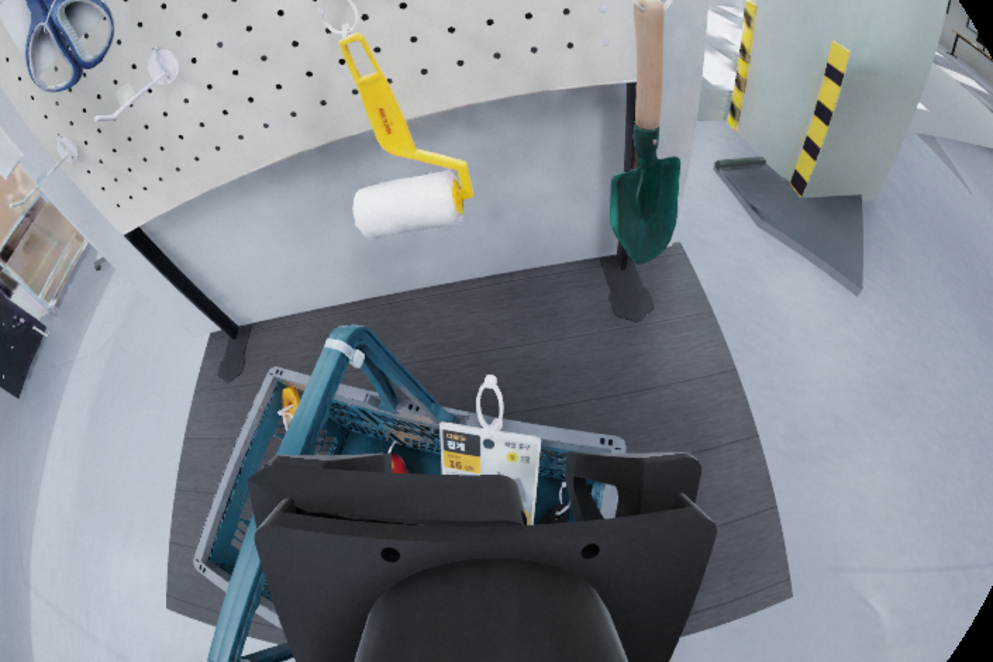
Where is the green trowel at (642, 213) vertically relative to where my hand is pointing, in the wrist camera image? Reply in plain English.
Answer:
About 139 millimetres up.
Does reaching the paint roller at (413, 211) mean moving the hand left or right? Reply in plain English.
Answer:
Should be left.
How far are the tips of the gripper jaws from the teal basket at (342, 417)? Reply in plain English.
Answer:
About 249 millimetres straight-line.
Say whether the point at (617, 216) is less than 400 millimetres from the pincer tips. Return a boolean.
Answer:
true
Measure the sideways offset of the green trowel at (642, 213) from the jaws. Reply in plain English.
Answer:
Close to 129 millimetres to the right.
What horizontal-and-vertical displacement aligns the gripper with the point at (713, 319)? Reply in plain English.
Answer:
Roughly 290 millimetres to the right and 47 millimetres up.
